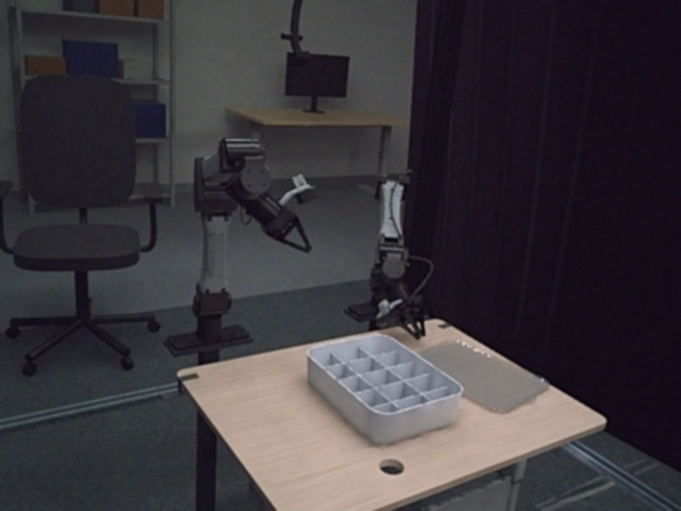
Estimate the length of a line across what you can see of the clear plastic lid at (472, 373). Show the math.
Real span ≈ 31.7 cm
Opposite edges: (420, 349), (532, 401)
Span in pixels = √((532 − 420)² + (401 − 349)²) = 123 px
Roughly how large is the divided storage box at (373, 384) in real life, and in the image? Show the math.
Real span ≈ 33.8 cm
Opposite edges: (317, 346), (437, 427)
Span in pixels = √((437 − 317)² + (427 − 346)²) = 145 px
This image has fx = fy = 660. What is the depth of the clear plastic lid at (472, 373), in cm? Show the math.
Depth = focal length × real span / span in pixels = 660 × 31.7 / 123 = 170.1 cm
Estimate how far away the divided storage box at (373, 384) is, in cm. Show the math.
Depth = focal length × real span / span in pixels = 660 × 33.8 / 145 = 153.8 cm
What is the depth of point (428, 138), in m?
2.85
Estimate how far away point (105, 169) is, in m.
2.87
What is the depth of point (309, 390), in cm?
148.9
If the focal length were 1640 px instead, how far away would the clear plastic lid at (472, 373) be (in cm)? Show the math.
Depth = focal length × real span / span in pixels = 1640 × 31.7 / 123 = 422.7 cm
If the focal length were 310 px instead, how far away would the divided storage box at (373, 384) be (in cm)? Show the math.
Depth = focal length × real span / span in pixels = 310 × 33.8 / 145 = 72.3 cm
